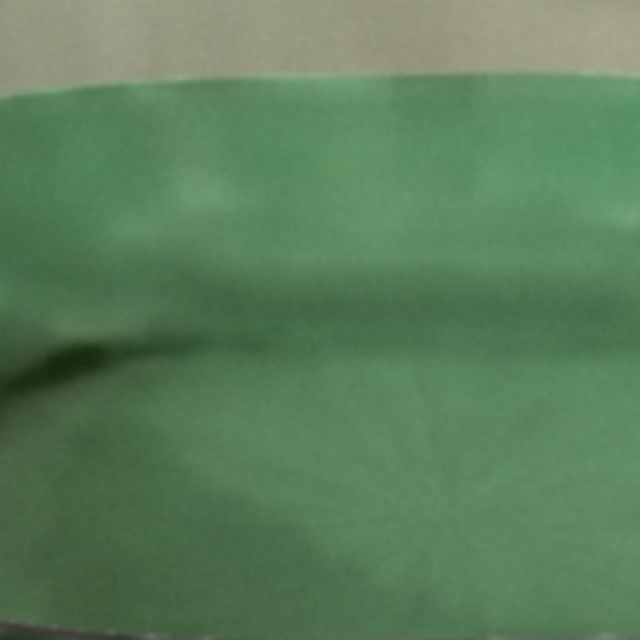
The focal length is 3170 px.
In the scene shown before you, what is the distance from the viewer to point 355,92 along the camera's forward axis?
13.51 inches

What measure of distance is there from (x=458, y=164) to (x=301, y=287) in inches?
0.88

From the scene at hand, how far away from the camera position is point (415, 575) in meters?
0.279

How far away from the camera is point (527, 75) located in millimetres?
345

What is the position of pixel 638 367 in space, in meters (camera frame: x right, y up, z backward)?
(0.033, -0.005, -0.324)

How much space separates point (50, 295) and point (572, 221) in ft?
0.187

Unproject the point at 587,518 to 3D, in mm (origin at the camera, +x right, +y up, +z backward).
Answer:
(24, -18, -290)

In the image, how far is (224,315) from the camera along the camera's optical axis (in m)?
0.333

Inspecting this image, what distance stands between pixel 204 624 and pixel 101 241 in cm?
7.4

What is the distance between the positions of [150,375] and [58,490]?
0.029 meters

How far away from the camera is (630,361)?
326 mm

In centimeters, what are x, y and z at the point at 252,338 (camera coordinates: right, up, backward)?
(-0.7, -0.2, -33.0)

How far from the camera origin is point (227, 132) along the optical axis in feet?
1.119

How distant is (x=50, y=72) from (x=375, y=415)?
5.86 inches

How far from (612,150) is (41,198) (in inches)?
2.43

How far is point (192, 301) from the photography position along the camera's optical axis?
33.4cm

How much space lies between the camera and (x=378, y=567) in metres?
0.281

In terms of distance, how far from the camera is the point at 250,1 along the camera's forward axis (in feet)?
1.504
